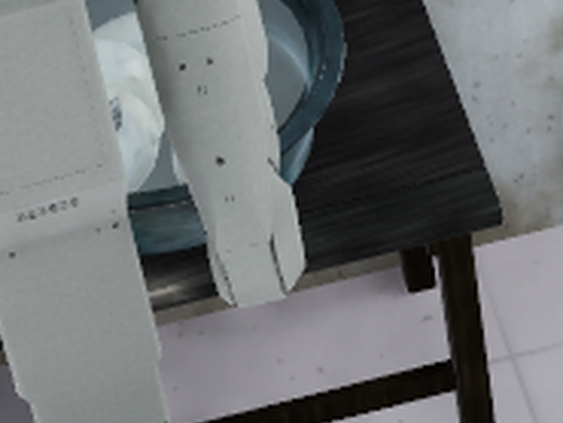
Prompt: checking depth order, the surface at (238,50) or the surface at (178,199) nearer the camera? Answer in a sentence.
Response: The surface at (238,50) is in front.

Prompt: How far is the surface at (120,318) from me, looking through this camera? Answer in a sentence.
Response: The depth is 3.61 metres.

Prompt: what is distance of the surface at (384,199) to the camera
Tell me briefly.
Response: Approximately 4.10 metres.

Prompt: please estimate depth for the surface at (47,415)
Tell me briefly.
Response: Roughly 3.69 metres.

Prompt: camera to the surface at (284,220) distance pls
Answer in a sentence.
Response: That's 3.40 metres.

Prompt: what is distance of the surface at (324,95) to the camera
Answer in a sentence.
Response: That's 4.03 metres.

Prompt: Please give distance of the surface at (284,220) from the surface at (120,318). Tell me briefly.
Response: Somewhere around 0.32 metres.

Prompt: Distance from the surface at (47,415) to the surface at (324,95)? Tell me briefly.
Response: Roughly 0.64 metres.

